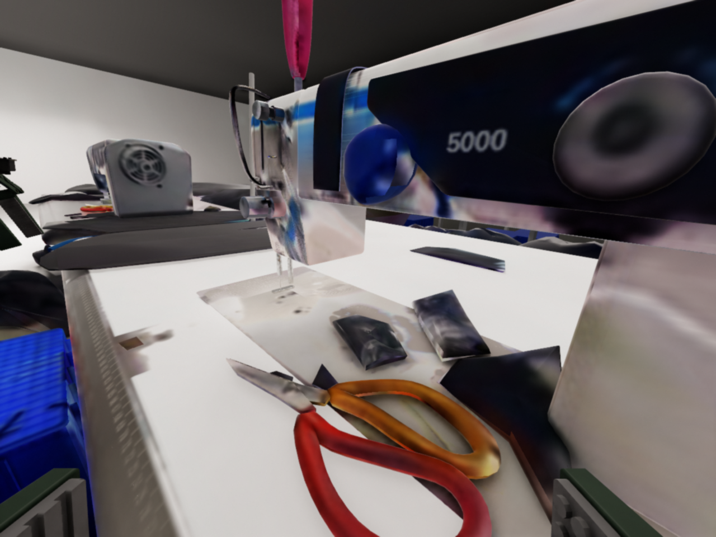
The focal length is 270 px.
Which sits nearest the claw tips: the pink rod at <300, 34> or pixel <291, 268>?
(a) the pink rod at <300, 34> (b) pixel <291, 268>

b

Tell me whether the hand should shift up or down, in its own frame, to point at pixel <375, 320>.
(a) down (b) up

a

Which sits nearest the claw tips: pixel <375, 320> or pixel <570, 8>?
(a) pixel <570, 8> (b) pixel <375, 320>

a

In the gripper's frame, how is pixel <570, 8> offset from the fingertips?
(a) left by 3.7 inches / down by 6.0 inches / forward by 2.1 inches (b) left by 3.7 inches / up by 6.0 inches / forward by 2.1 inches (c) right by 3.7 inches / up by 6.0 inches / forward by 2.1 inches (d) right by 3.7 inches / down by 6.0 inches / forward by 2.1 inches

c

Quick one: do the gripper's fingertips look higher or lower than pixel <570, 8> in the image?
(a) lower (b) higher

a

